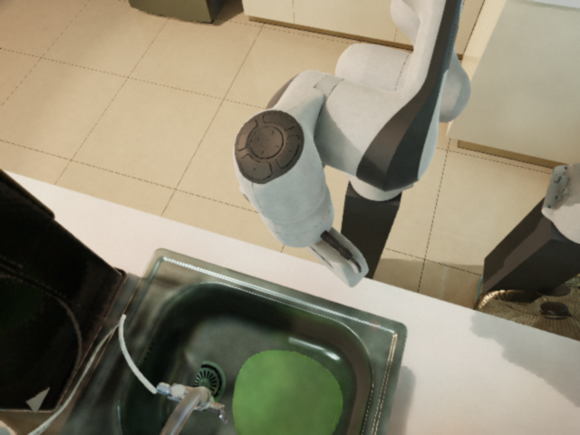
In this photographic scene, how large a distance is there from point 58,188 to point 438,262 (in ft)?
4.700

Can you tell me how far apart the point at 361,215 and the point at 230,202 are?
936 mm

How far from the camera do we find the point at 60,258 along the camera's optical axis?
69.3 centimetres

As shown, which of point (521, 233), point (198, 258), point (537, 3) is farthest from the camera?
point (537, 3)

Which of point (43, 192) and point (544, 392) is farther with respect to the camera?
point (43, 192)

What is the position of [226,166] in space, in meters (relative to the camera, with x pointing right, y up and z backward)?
(-0.315, 0.253, -2.047)

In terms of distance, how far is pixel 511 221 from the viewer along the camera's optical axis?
6.000 ft

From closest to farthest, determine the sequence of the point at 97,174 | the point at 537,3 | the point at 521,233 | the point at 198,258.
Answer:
the point at 198,258, the point at 521,233, the point at 537,3, the point at 97,174

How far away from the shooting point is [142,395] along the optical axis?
0.884 m

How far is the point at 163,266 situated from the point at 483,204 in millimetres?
1508

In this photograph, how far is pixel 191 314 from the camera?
0.995 meters

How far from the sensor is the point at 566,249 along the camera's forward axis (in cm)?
101.3

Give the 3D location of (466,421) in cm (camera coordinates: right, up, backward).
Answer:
(31.7, -36.8, -74.7)

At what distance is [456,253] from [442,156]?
50.5 centimetres

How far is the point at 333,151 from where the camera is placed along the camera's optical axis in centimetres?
43.2

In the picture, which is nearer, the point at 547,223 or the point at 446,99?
the point at 446,99

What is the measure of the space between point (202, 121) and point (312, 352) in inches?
59.85

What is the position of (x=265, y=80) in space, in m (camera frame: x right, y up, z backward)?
(-0.133, 0.761, -2.299)

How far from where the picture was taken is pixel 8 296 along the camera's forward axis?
612mm

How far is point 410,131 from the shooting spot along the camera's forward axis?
1.285ft

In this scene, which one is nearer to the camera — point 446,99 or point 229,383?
point 446,99

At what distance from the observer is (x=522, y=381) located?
77.3 centimetres

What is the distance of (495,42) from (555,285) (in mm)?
869
